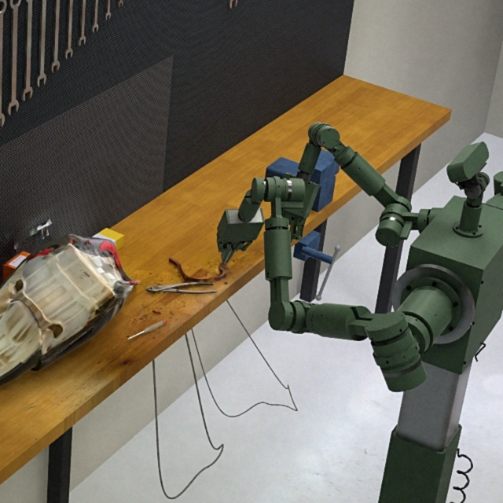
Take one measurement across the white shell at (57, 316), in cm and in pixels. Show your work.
True size ≈ 25.7 cm
Endpoints: (23, 260), (77, 347)
Size in pixels = √((77 - 23)² + (347 - 260)²) = 102 px
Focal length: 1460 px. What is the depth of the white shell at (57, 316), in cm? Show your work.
Distance from the camera = focal length · true size / size in pixels = 1460 · 25.7 / 102 = 367.9 cm
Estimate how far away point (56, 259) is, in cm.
360.5
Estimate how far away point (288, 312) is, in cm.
326.7
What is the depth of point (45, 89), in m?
3.632
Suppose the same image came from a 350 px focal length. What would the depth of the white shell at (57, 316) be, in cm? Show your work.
Distance from the camera = focal length · true size / size in pixels = 350 · 25.7 / 102 = 88.2 cm
